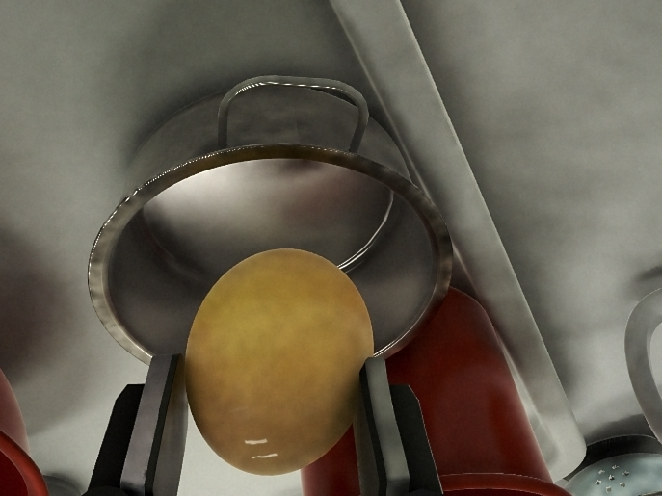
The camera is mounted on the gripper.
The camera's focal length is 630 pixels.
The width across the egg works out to 4 centimetres.
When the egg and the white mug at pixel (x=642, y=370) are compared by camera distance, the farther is the white mug.
